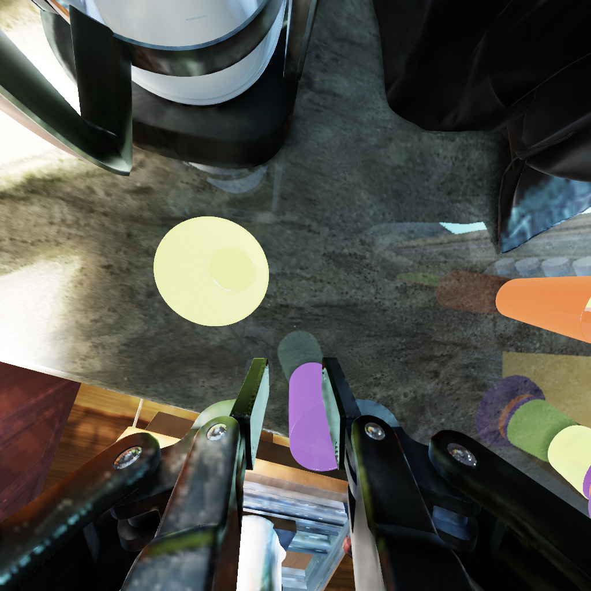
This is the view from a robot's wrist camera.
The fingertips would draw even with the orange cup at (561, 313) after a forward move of 4.4 in.
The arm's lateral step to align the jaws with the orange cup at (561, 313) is 11.7 in to the right.
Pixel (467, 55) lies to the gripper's right.
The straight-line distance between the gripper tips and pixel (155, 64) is 8.0 in.
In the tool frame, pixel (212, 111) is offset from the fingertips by 2.9 in to the left, 7.3 in up and 4.1 in forward.
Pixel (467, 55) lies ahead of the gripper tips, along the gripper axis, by 5.8 in.
